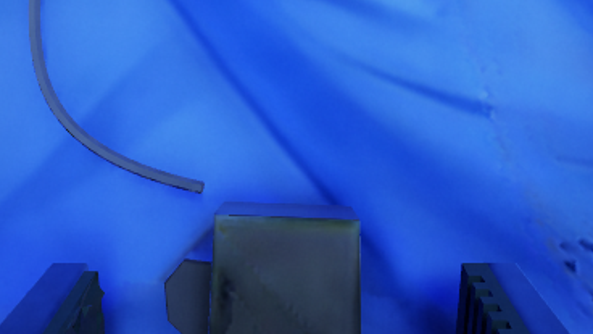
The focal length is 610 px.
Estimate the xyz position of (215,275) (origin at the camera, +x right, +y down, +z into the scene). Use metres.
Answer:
(-0.013, 0.018, 0.102)

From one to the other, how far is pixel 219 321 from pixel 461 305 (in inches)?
1.56

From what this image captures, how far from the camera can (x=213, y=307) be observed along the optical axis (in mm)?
102

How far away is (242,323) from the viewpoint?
10.2cm

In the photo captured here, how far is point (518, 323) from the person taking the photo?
8.3 cm

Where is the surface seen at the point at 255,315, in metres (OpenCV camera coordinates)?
(-0.007, 0.025, 0.102)

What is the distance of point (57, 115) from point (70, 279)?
0.114 ft

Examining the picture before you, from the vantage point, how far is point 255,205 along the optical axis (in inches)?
4.44

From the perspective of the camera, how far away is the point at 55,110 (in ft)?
0.37

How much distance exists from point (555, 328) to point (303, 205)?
0.05 m

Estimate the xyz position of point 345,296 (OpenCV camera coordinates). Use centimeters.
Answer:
(0.8, 2.1, 10.2)

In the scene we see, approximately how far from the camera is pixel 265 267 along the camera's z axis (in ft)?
0.33

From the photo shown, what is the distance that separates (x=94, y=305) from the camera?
0.314 ft

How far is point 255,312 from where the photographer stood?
10.2cm

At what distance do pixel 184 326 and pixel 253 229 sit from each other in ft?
0.10

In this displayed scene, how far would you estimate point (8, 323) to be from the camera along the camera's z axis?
83 millimetres

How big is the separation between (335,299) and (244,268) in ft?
0.05
